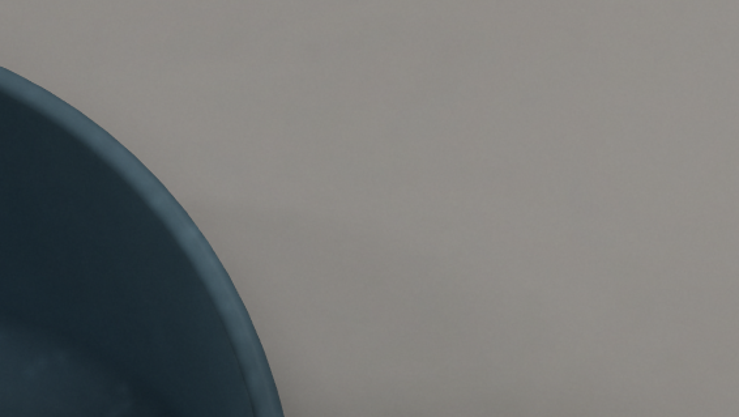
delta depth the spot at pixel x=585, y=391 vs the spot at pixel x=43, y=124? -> 4.1 cm.
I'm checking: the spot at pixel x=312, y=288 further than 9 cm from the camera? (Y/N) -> Y.
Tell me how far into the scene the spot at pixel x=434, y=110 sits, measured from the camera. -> 20.3 cm.
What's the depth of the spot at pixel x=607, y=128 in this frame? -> 19.9 cm.
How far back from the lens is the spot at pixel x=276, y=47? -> 21.0 cm.
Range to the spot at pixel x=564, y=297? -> 18.7 cm.
